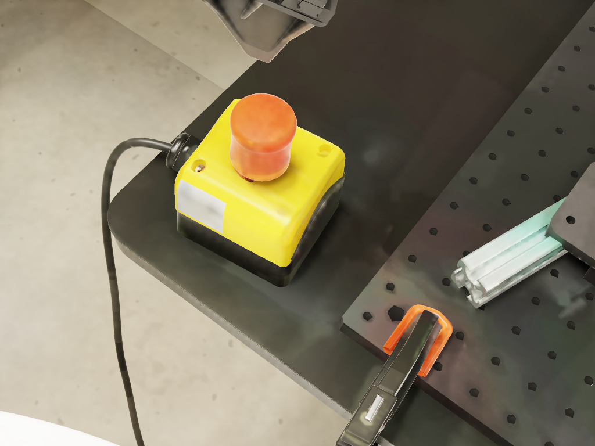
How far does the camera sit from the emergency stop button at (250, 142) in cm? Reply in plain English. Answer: It's roughly 52.1 cm from the lens.
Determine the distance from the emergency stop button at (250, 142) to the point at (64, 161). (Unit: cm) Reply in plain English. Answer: They're about 111.6 cm apart.
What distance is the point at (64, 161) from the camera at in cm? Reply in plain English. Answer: 157.8 cm from the camera.
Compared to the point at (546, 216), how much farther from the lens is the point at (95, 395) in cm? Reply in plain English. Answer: Estimated 78.8 cm.
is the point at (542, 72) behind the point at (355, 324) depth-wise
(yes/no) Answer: Yes
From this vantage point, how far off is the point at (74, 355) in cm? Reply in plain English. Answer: The camera is 141.2 cm from the point at (74, 355).
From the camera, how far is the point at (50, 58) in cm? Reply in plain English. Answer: Roughly 168.1 cm from the viewpoint.
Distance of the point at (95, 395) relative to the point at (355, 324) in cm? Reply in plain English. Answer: approx 89.7 cm
